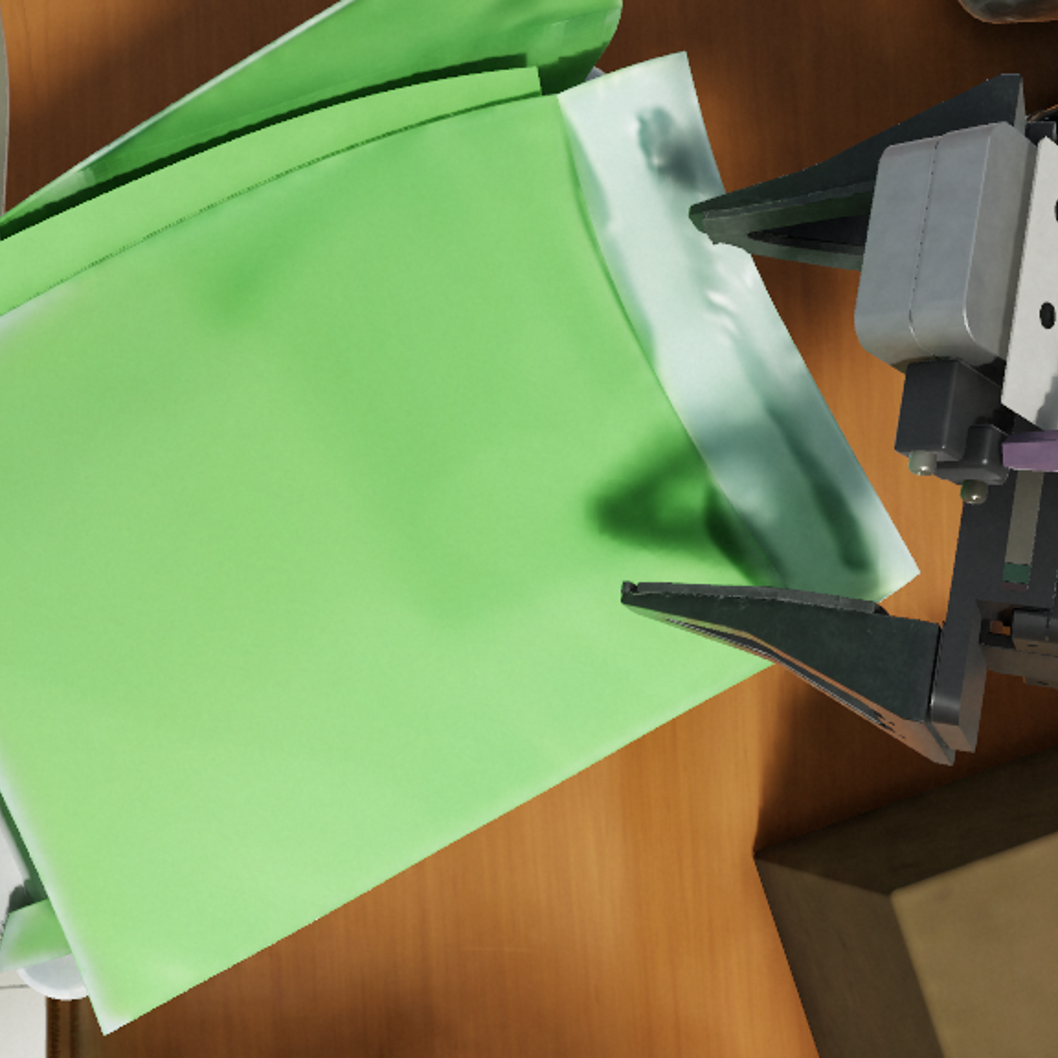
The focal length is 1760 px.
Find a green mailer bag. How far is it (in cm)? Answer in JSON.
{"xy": [232, 586], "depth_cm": 42.9}
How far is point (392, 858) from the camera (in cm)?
44.0
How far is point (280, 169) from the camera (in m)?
0.44
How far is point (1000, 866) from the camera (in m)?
0.47
